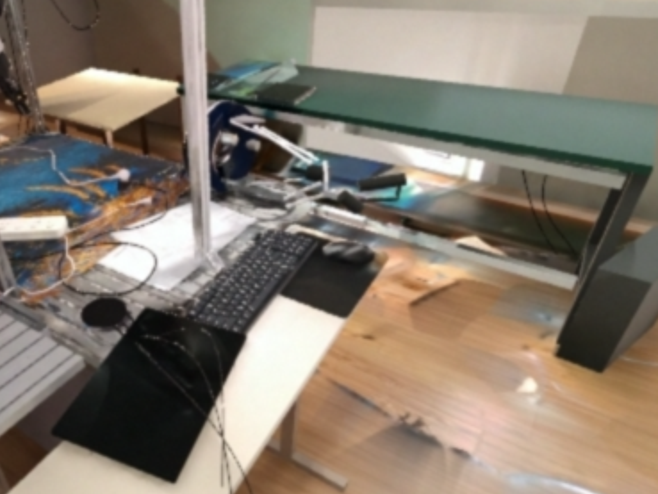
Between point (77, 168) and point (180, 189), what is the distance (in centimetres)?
40.5

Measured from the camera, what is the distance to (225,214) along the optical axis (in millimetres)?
1315

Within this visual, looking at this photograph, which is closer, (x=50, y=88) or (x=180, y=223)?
(x=180, y=223)

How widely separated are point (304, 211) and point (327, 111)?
83.8 centimetres

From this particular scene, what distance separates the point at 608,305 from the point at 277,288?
1.315 m

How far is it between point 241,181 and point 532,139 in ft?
3.438

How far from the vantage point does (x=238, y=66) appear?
2680 mm

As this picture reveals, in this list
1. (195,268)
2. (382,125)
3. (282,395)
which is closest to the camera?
(282,395)

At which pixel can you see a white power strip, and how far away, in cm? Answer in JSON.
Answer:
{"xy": [50, 227], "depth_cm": 115.8}

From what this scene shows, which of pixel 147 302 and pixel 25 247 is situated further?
pixel 25 247

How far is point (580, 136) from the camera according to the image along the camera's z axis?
194.0 centimetres

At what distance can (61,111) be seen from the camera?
2287 mm

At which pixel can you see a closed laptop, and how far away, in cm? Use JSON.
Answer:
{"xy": [147, 436], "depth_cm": 72.6}

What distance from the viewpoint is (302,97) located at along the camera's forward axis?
2202 mm

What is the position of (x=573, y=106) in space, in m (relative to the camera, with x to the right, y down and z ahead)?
(0.842, -0.514, 2.212)

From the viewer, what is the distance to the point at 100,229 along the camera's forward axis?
122.5 cm

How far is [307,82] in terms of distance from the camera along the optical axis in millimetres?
2435

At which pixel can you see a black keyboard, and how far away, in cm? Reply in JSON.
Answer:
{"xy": [263, 280], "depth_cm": 109.0}

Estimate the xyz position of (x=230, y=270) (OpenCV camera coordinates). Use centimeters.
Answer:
(-22.5, 5.2, 111.5)

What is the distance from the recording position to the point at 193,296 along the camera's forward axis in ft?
3.398

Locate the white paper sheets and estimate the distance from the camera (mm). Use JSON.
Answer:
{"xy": [166, 245], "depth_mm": 1170}
